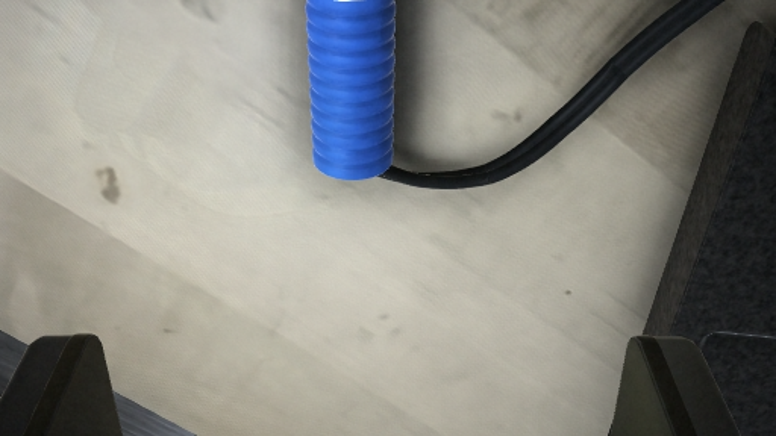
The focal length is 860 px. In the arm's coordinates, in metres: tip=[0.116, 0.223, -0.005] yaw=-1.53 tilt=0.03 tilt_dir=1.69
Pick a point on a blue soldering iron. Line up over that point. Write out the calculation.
Blue soldering iron: pixel (356, 76)
Where the gripper would land: (387, 88)
Gap right in the image ≈ -0.006 m
Gap up in the image ≈ 0.003 m
Image right, in the arm's axes = (cos(yaw), sin(yaw)) = (cos(-1.53), sin(-1.53)) = (0.041, -0.999)
Image up, in the arm's axes = (-sin(yaw), cos(yaw)) = (0.999, 0.041)
Move = gap right × image right + gap up × image up = -0.006 × (0.041, -0.999) + 0.003 × (0.999, 0.041) = (0.003, 0.006) m
Target = tip + move = (0.116, 0.223) + (0.003, 0.006) = (0.119, 0.229) m
Distance to move = √(0.003² + 0.006²) = 0.007 m
Already lined up (within 0.02 m)? 0.007 < 0.02, so yes
